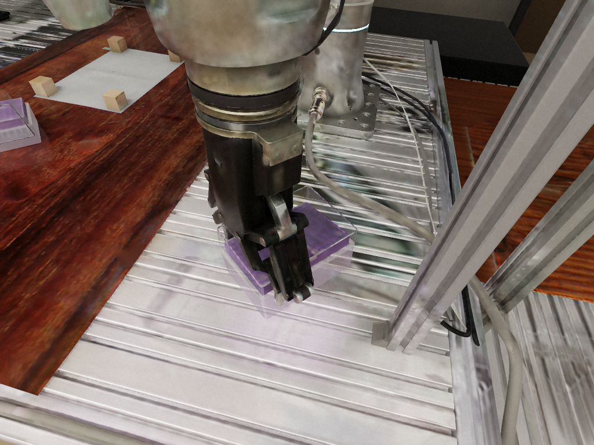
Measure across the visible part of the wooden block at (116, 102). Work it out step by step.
Actual size ≈ 4.9 cm
Edge pixels: (111, 88), (120, 111)
Size in the image = √((120 − 111)² + (111 − 88)²) = 25 px
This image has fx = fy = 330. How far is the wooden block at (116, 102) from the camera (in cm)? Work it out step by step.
Depth = focal length × actual size ÷ size in the image = 330 × 4.9 ÷ 25 = 64.7 cm
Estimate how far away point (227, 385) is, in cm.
34.2
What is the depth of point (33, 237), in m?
0.46
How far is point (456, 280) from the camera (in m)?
0.26
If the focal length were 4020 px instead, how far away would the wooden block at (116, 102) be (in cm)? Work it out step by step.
Depth = focal length × actual size ÷ size in the image = 4020 × 4.9 ÷ 25 = 787.9 cm
